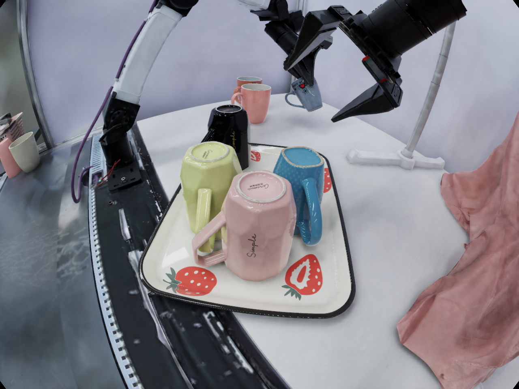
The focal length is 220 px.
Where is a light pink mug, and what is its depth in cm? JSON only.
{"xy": [246, 238], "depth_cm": 19.8}
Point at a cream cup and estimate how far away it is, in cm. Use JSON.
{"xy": [24, 158], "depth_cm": 35.2}
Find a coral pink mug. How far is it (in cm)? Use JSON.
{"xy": [251, 98], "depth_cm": 53.7}
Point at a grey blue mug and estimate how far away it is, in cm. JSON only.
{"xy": [306, 93], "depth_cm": 51.3}
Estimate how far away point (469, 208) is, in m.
0.355
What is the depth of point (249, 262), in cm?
22.1
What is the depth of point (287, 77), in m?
0.906
